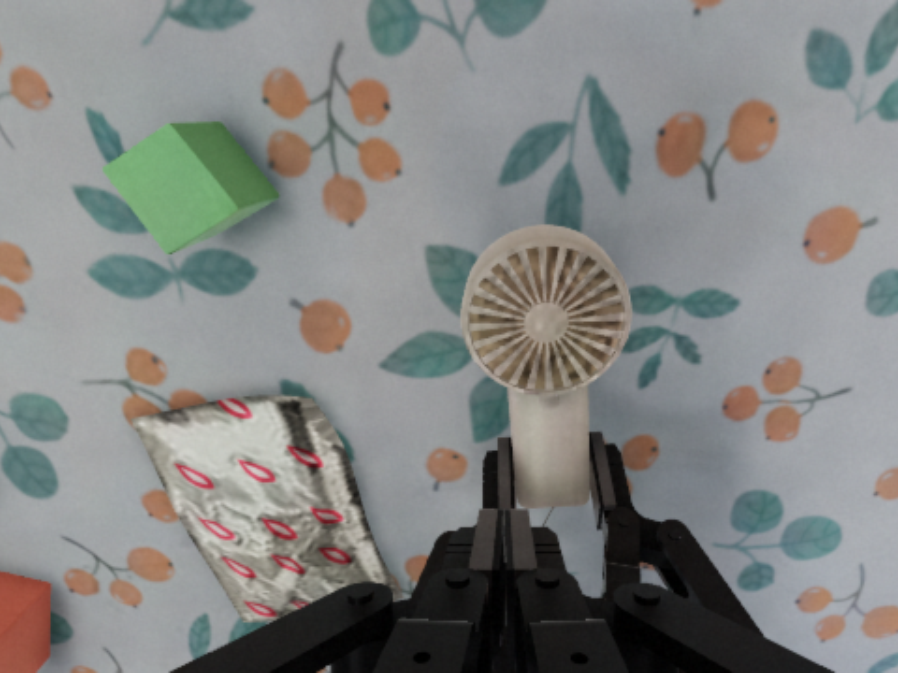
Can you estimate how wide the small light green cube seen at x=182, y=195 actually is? 5.0 cm.
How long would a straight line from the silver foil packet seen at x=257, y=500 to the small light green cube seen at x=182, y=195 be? 17.1 cm.
